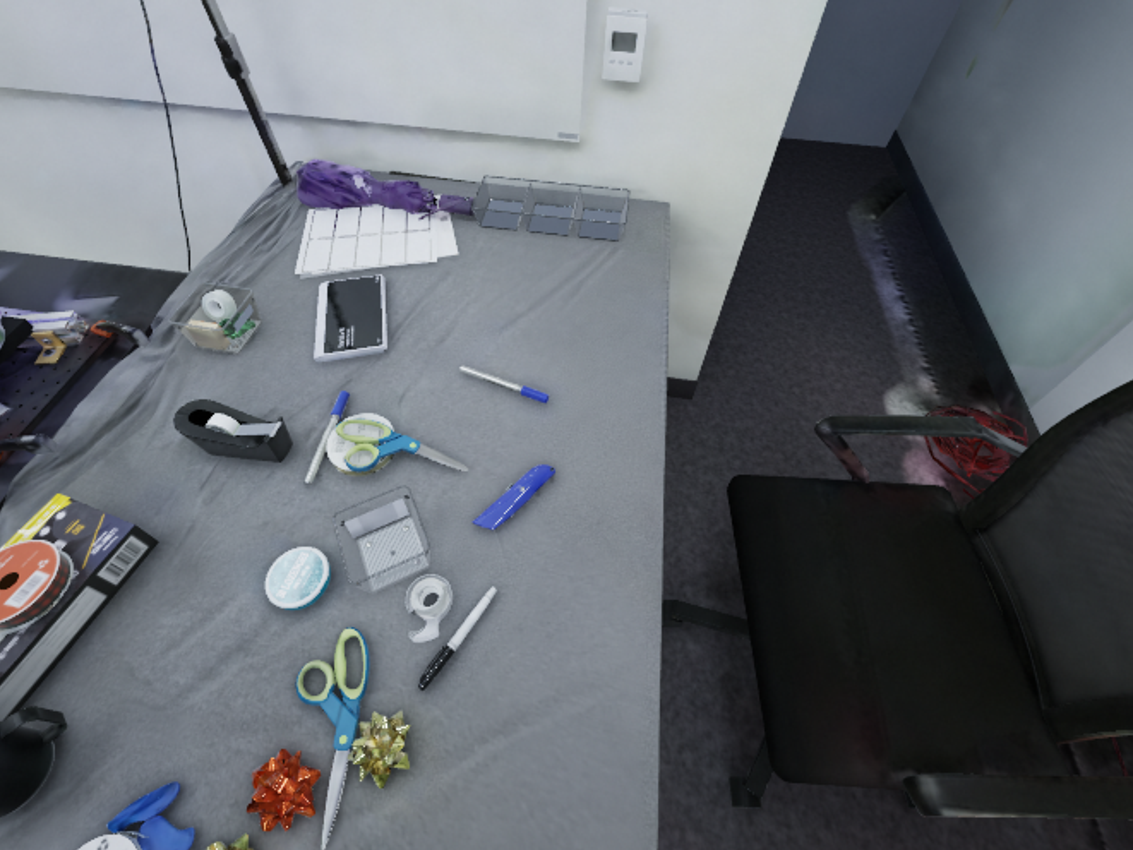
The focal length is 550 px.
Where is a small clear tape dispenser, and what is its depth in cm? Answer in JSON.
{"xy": [422, 585], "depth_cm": 70.2}
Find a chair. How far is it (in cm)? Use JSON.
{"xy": [1077, 658], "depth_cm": 86.3}
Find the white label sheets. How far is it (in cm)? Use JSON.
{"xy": [347, 230], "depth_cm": 118.5}
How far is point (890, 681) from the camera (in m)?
0.894
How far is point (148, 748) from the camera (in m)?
0.608
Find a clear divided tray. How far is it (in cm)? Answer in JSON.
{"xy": [600, 223], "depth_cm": 114.1}
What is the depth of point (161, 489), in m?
0.803
